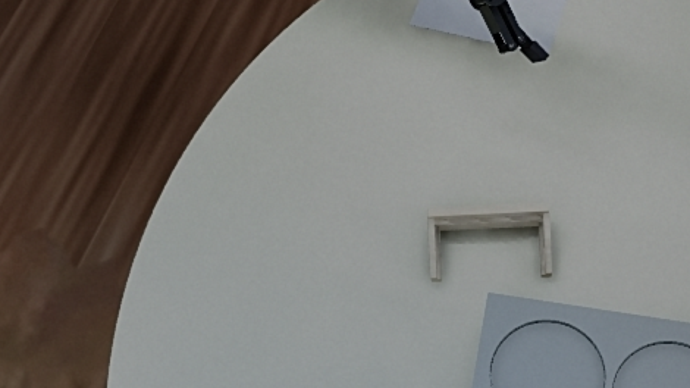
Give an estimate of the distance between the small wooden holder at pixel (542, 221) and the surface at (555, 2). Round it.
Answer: Straight line: 25 cm.
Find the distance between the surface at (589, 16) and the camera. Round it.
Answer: Roughly 101 cm from the viewpoint.
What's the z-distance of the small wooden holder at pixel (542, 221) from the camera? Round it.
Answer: Somewhere near 89 cm.
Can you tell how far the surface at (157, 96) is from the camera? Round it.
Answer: The camera is 196 cm from the surface at (157, 96).
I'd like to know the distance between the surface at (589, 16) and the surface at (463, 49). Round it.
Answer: Looks like 13 cm.
